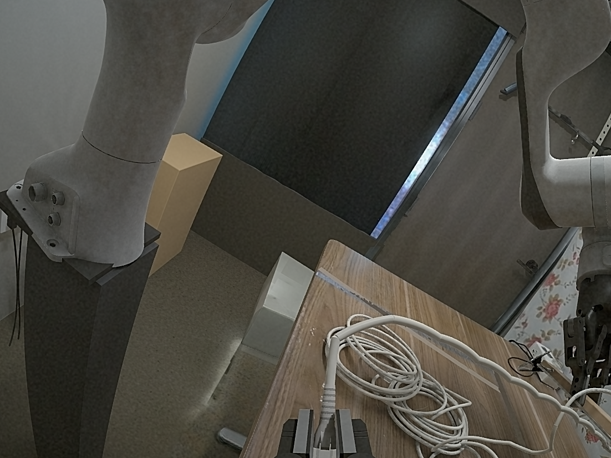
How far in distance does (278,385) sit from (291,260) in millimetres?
1639

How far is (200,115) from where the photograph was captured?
188.1 centimetres

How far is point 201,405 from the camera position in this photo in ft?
4.086

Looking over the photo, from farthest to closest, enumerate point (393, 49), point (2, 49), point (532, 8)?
point (393, 49) > point (2, 49) > point (532, 8)

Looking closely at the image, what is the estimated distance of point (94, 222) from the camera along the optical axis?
0.377 meters

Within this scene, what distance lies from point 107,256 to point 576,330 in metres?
0.571

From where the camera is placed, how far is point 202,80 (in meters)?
1.641

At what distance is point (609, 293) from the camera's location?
13.39 inches

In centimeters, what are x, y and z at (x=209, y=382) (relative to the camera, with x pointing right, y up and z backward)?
(-39.3, -62.3, -136.3)

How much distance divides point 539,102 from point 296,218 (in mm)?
1795

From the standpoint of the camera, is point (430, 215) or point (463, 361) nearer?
point (463, 361)

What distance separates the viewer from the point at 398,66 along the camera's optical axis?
175.8 cm

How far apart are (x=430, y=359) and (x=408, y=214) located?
1.481 m

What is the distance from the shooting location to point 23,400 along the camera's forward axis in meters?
0.837

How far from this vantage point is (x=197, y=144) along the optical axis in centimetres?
173.3

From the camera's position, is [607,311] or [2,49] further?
[2,49]

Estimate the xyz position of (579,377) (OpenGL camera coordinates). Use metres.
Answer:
(0.319, -0.179, -0.319)
